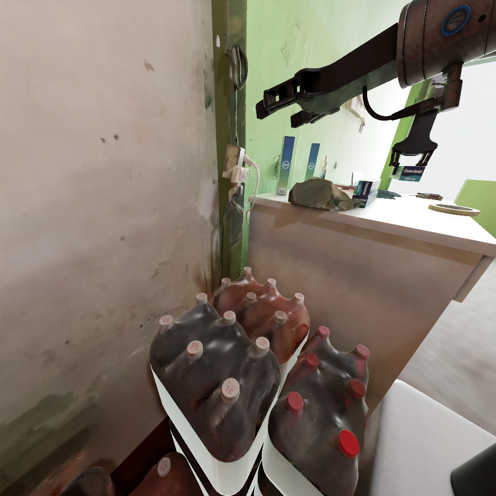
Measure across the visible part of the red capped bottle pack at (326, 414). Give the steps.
Real size ~ 17.6 cm
Edges: (274, 405), (365, 421)
Size in pixels = sqrt((365 - 274)**2 + (421 - 405)**2) = 92 px
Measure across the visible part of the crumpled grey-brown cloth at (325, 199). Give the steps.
Real size ~ 7.8 cm
Edges: (324, 210), (329, 180)
Size in pixels = sqrt((329 - 324)**2 + (210 - 180)**2) = 30 px
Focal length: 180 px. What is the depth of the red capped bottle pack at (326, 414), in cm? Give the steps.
Distance = focal length * real size / size in pixels = 180 * 17.6 / 92 = 34.4 cm
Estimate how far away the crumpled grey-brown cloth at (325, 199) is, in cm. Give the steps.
Distance = focal length * real size / size in pixels = 180 * 7.8 / 30 = 46.8 cm
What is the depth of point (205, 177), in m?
0.558
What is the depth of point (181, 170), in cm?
49.4
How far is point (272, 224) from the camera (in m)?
0.586
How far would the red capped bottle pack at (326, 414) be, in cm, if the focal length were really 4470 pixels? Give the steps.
Distance = focal length * real size / size in pixels = 4470 * 17.6 / 92 = 855.1 cm
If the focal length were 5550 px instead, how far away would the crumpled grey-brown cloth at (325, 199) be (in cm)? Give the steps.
Distance = focal length * real size / size in pixels = 5550 * 7.8 / 30 = 1443.0 cm
